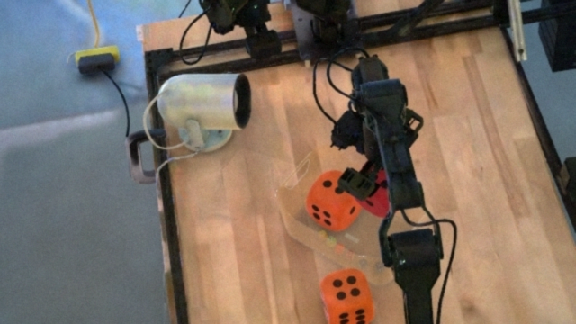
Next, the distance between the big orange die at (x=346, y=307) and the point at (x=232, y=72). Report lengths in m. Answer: 0.66
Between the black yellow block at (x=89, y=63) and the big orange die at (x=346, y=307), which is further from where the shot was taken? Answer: black yellow block
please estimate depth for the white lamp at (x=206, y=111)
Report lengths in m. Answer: 2.41
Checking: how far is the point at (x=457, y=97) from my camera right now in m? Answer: 2.54
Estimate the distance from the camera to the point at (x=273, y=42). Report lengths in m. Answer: 2.30
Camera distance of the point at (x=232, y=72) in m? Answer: 2.62
